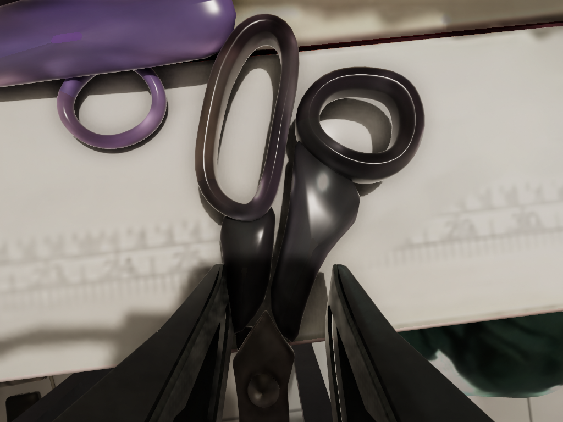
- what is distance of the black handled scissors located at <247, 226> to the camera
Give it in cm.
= 11.1
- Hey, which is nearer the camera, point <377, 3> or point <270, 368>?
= point <270, 368>
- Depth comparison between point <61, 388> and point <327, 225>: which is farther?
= point <61, 388>
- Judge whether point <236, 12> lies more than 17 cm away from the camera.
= no
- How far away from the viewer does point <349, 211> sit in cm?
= 11.1
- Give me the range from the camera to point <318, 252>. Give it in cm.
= 10.8
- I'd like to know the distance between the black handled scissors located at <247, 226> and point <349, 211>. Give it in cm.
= 3.3
